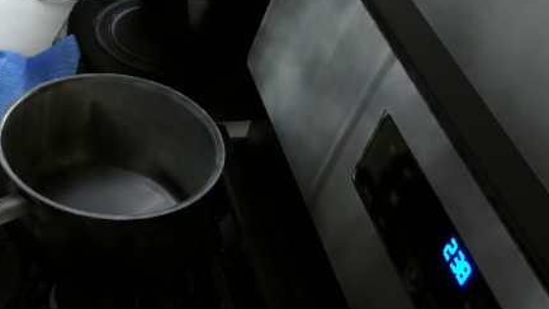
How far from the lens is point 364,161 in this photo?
0.781 m

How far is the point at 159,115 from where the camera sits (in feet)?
3.068

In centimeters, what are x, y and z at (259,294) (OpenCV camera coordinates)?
(-1.4, 11.9, 89.7)

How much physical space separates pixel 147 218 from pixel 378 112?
0.190 metres

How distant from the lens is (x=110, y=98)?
931 millimetres

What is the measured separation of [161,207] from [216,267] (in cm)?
7.8

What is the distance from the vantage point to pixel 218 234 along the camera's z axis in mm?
978

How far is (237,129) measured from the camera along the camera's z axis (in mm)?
1114

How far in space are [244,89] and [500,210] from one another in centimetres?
50.6

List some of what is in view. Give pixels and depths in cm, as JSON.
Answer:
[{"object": "steel saucepan", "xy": [98, 156], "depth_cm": 96.4}]

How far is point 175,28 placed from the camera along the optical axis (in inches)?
41.23

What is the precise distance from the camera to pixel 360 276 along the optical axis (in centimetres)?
76.5

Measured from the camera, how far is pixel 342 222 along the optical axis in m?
0.797

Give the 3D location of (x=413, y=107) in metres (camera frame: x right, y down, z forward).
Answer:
(0.095, -0.033, 0.726)
